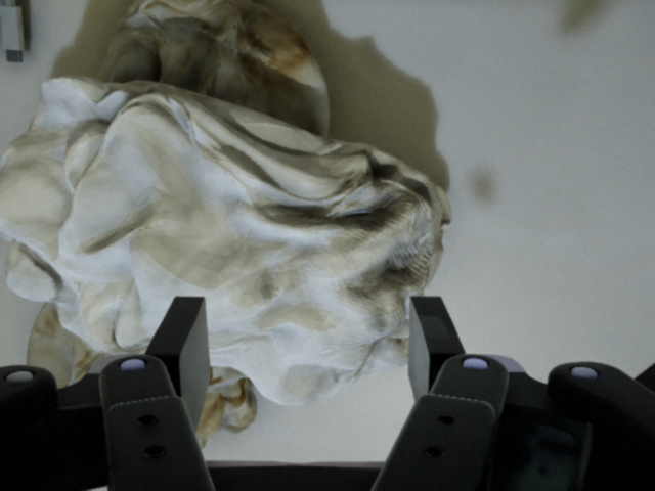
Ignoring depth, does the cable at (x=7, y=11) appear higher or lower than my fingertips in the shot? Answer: higher
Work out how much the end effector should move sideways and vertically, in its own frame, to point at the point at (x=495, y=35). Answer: right by 0.083 meters, then up by 0.074 meters
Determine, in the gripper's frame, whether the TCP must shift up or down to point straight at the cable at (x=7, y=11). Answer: up
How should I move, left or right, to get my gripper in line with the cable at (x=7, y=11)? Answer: left
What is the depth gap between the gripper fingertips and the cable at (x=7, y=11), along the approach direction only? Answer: 0.194 meters
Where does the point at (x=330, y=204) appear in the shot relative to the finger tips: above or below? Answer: above
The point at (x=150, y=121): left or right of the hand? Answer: left
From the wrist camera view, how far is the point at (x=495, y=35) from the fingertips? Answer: 0.217 meters
